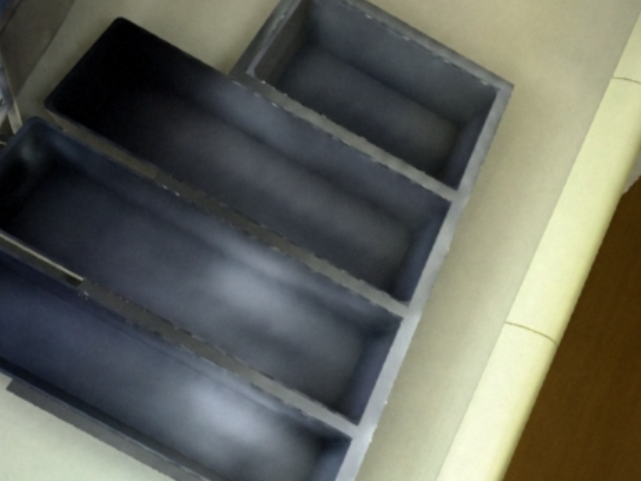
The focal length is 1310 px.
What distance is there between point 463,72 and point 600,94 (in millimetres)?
95

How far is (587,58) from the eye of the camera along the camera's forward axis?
2.354 feet

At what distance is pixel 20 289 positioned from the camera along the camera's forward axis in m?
0.64

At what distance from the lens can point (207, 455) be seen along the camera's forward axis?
2.061 feet

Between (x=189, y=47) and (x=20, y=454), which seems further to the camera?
(x=189, y=47)

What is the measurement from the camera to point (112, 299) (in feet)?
1.99

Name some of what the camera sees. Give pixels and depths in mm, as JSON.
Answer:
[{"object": "grey caddy", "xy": [234, 205], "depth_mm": 668}]

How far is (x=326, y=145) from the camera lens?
25.59 inches

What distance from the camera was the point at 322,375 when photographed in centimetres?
64.6

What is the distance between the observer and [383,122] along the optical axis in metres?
0.69

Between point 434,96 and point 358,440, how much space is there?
193 mm

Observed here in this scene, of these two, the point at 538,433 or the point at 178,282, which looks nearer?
the point at 178,282

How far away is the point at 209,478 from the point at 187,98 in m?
0.20

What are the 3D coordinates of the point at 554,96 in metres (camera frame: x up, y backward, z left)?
(0.078, -0.709, -0.127)

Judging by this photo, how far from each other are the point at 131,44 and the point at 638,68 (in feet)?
0.90

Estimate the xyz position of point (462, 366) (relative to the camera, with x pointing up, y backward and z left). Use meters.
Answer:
(-0.064, -0.657, -0.071)

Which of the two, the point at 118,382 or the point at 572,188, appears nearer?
the point at 118,382

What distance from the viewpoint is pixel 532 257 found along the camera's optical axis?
0.68 m
